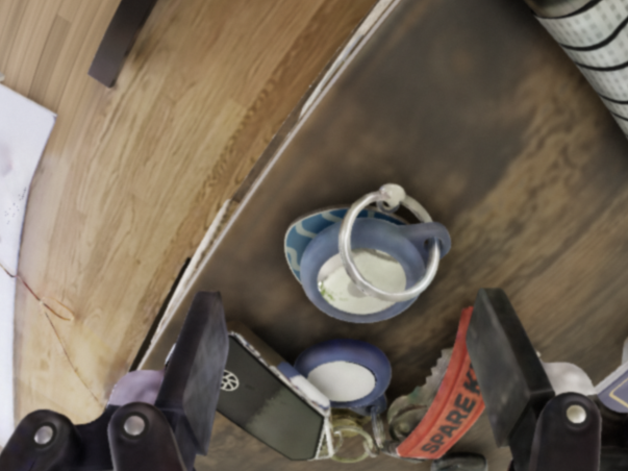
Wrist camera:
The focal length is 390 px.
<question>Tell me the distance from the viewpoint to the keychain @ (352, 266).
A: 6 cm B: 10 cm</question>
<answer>B</answer>
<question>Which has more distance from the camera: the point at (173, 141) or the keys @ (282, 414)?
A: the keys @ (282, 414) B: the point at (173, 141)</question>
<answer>B</answer>
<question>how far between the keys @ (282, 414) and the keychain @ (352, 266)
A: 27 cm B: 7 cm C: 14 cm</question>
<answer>B</answer>
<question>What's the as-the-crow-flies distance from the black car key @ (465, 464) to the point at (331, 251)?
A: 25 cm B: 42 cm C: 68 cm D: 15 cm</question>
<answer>D</answer>
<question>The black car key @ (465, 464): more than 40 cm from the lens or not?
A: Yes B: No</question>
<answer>B</answer>
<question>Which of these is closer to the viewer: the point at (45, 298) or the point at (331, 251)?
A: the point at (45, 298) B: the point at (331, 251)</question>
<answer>B</answer>
